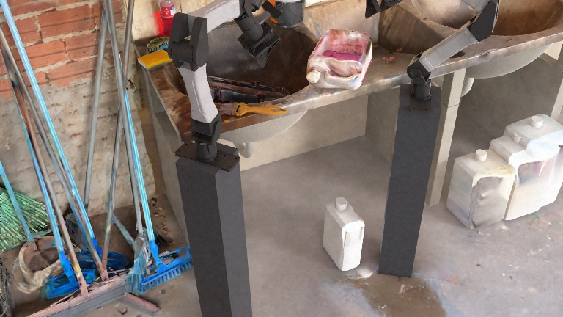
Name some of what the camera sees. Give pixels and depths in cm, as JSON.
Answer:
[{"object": "yellow sponge", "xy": [151, 63], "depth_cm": 220.0}, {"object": "squeegee", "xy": [94, 295], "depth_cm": 239.6}, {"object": "white jug", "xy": [530, 165], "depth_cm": 256.8}]

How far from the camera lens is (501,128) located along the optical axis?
10.449 ft

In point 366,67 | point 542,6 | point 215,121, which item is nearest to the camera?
point 215,121

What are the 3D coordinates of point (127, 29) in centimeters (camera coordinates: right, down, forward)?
(-57.6, -48.2, 219.2)

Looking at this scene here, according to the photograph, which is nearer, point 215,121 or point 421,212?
point 215,121

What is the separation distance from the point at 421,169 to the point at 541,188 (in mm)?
890

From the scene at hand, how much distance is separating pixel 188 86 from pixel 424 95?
0.840 metres

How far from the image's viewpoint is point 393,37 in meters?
2.662

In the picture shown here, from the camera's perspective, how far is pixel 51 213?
92.63 inches

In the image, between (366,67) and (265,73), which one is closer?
(366,67)

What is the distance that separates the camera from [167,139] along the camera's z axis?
2350 millimetres

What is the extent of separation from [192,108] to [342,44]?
77.0cm

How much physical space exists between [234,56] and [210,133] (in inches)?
35.19

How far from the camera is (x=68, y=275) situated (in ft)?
8.061

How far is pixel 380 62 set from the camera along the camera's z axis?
8.159 ft

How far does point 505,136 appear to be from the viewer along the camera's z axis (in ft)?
8.860

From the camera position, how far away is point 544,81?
281.2 cm

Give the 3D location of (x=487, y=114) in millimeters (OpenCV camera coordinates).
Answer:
(1149, -244, 3268)
